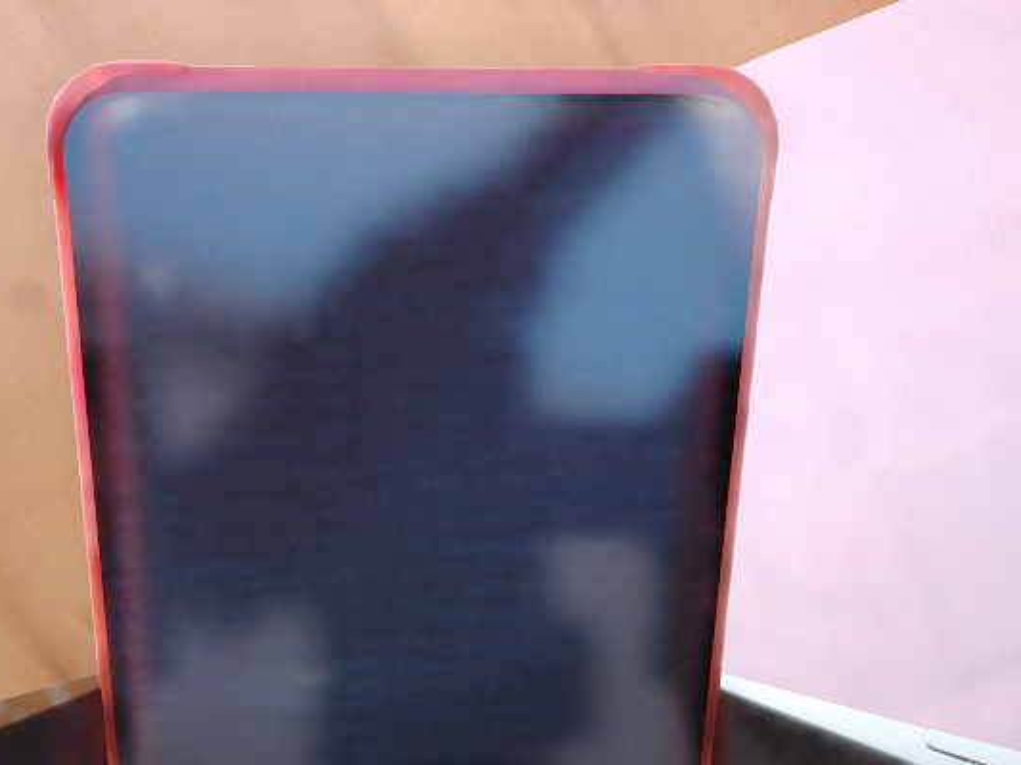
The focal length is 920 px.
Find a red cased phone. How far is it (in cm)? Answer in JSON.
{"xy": [443, 445], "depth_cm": 10.3}
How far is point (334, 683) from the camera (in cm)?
11.1
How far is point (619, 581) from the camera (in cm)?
10.8
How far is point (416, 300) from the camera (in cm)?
9.9
